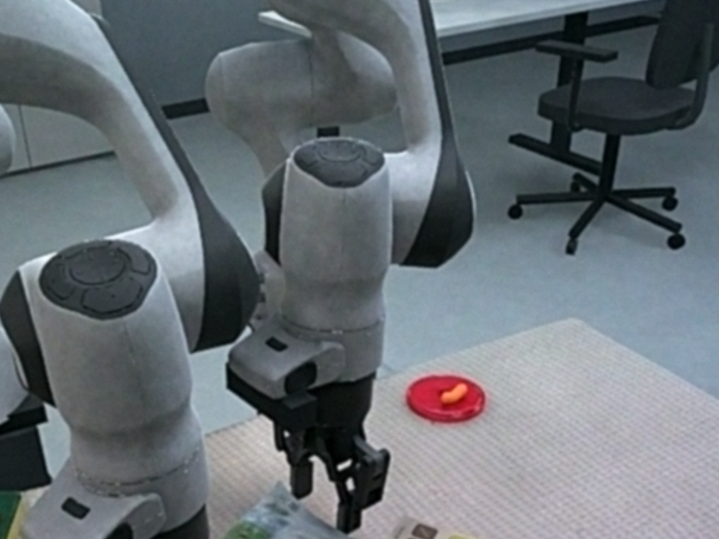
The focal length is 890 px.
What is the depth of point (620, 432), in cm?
106.1
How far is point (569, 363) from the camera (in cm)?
119.7
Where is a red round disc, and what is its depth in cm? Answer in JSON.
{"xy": [427, 389], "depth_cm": 114.5}
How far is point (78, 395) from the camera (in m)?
0.521
